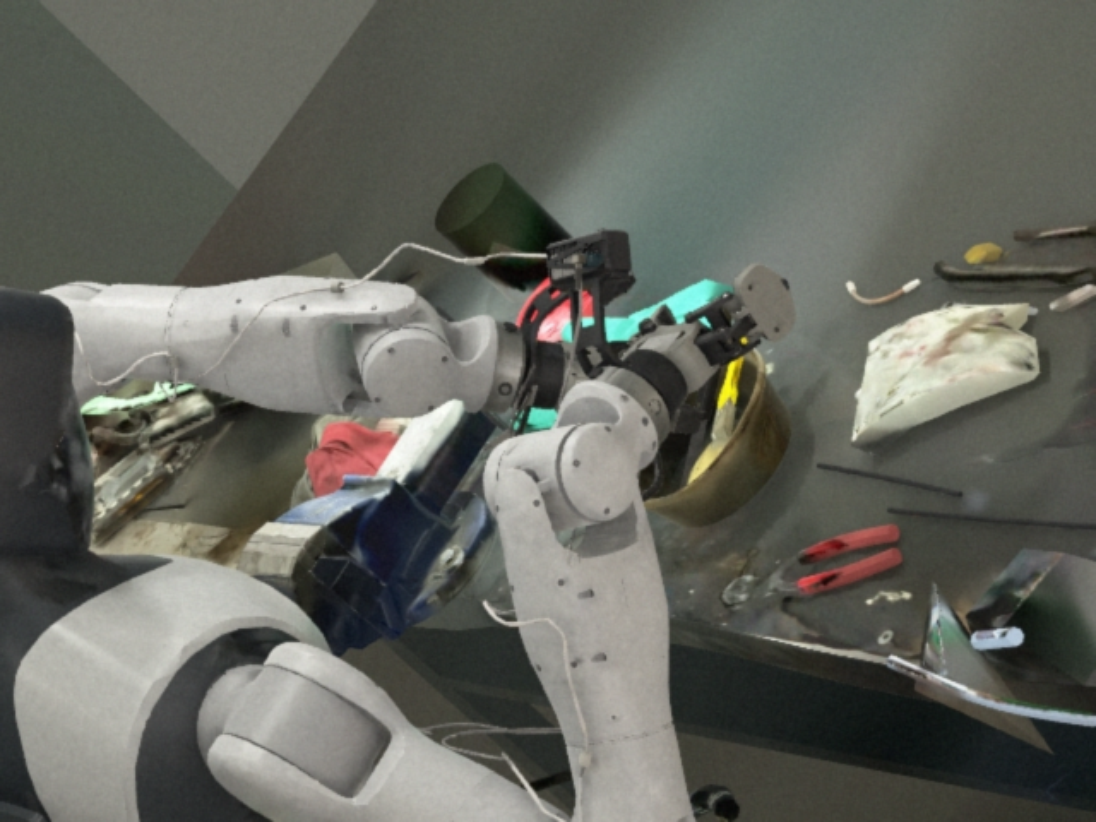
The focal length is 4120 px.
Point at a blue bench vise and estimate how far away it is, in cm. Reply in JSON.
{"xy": [449, 540], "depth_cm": 382.1}
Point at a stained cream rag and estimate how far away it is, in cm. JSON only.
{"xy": [976, 363], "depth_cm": 339.9}
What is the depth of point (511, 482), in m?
3.04
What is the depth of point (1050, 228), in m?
3.50
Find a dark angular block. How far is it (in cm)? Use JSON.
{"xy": [1055, 610], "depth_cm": 309.6}
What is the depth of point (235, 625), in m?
3.27
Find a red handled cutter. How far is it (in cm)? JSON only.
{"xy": [737, 589], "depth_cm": 346.0}
